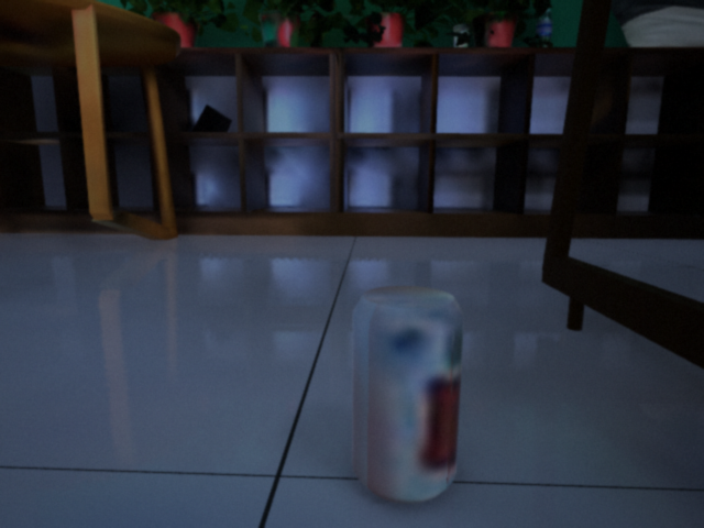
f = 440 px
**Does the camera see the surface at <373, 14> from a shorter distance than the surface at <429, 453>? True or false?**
false

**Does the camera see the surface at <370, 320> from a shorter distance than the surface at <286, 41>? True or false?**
true

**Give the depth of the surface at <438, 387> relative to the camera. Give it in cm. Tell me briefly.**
The camera sees the surface at <438, 387> at a depth of 24.0cm.

